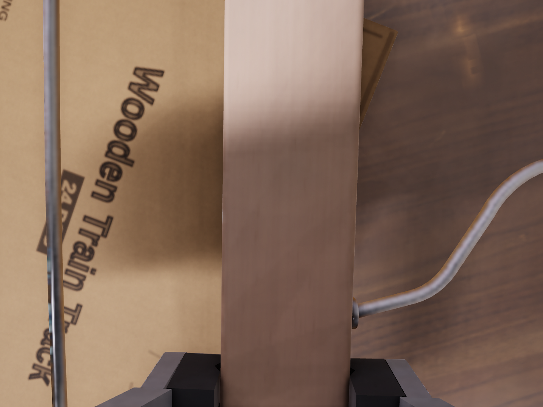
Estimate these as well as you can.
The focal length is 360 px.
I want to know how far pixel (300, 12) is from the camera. 6.8 cm.
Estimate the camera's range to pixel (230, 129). 7.0 cm.
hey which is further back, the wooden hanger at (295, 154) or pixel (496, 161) Pixel (496, 161).
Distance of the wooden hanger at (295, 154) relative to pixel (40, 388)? 13.6 cm.
